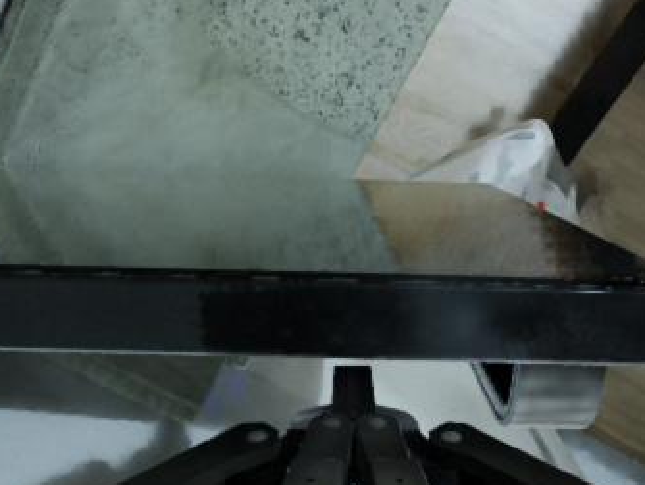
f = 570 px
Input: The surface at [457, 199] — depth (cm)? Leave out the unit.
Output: 32.1
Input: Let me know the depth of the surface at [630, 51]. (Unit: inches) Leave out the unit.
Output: 44.8
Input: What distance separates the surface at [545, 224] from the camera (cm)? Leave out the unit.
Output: 25.0
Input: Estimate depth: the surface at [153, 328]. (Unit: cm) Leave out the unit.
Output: 16.8
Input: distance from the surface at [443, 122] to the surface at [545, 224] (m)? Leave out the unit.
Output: 1.050
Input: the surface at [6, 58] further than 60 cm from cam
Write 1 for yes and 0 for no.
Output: 0
